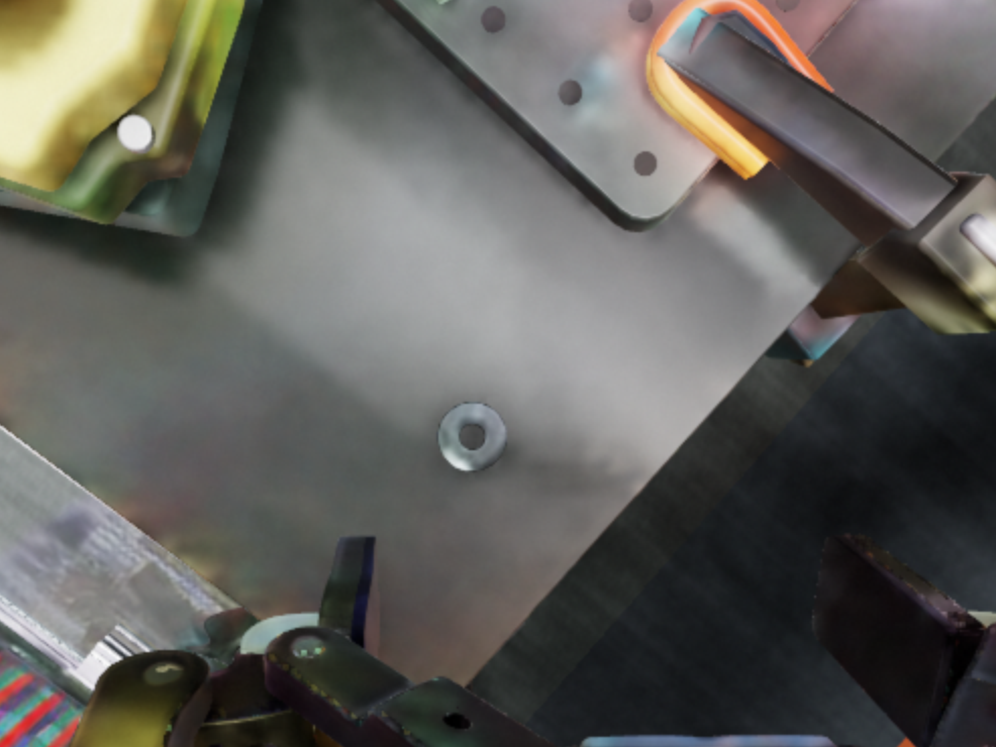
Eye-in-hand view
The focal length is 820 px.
Prompt: For my lab report, what is the width of the washer, in millimetres? Leave out the unit.
Response: 19

